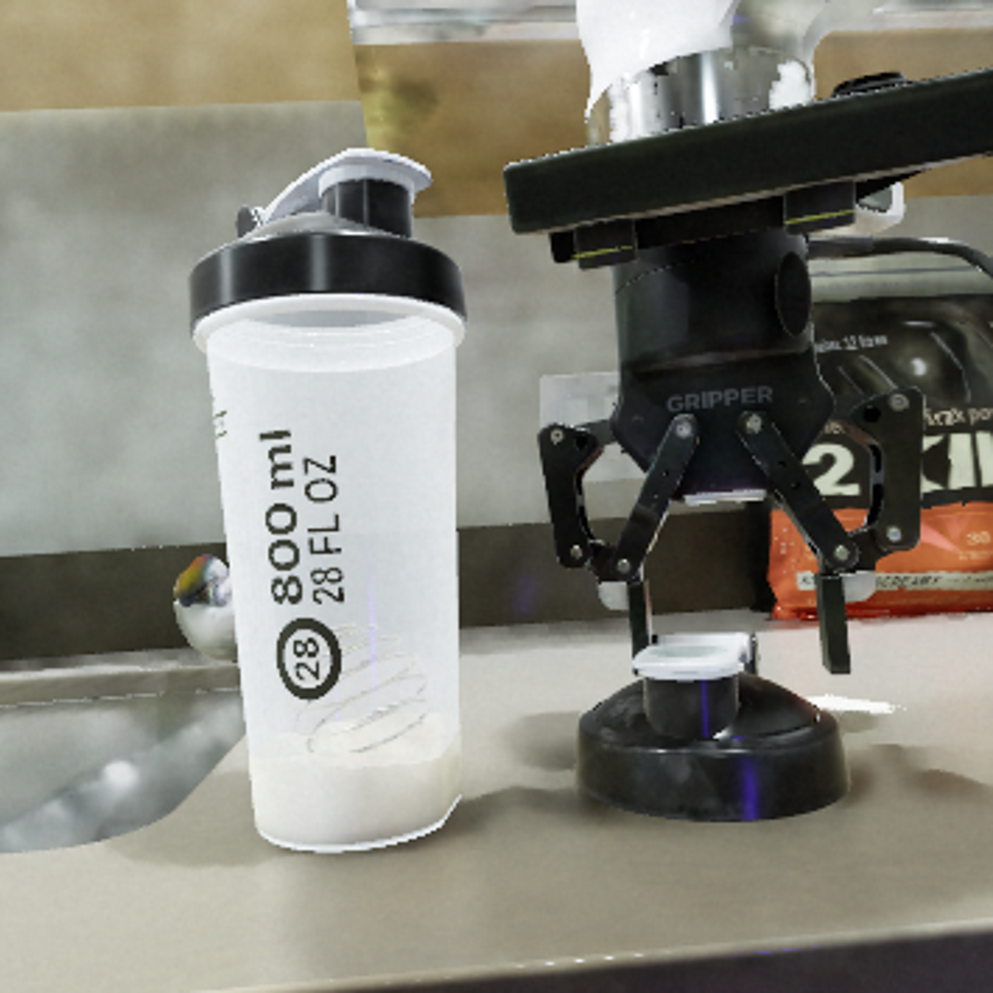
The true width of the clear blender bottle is 7.5 cm.
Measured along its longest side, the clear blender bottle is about 16.8 cm.
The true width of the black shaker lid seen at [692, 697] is 8.9 cm.
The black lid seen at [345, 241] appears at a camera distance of 23.1 cm.
